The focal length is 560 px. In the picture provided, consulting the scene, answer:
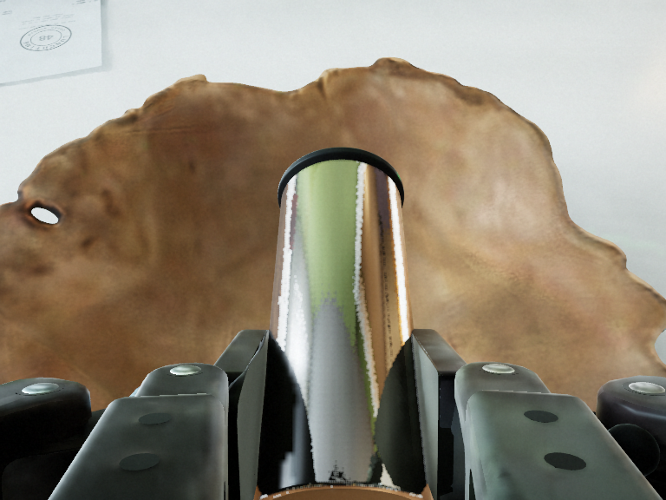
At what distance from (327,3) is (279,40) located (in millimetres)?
59

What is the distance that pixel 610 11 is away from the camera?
0.397 m

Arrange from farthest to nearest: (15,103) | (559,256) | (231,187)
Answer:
(15,103) > (231,187) > (559,256)

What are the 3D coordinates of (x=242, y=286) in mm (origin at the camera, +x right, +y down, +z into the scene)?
(-37, 15, 227)

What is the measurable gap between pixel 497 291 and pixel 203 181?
0.420ft

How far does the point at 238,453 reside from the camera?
0.078 metres

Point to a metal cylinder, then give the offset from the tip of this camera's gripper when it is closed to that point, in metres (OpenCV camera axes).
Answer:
[316,346], offset (-0.005, -0.010, -0.021)

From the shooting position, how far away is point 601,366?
0.599 ft

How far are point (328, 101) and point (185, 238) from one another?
0.091 m

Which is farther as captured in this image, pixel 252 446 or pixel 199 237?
pixel 199 237

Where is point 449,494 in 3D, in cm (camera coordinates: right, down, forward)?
(1.9, 3.9, 8.9)

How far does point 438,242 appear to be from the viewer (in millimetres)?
233

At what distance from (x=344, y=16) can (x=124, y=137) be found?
0.735ft

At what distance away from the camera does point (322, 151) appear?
139 millimetres

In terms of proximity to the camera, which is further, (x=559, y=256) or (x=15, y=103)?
(x=15, y=103)

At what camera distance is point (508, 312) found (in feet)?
0.683

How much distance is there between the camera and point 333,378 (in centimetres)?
10.0

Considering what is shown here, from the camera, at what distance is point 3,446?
65 millimetres
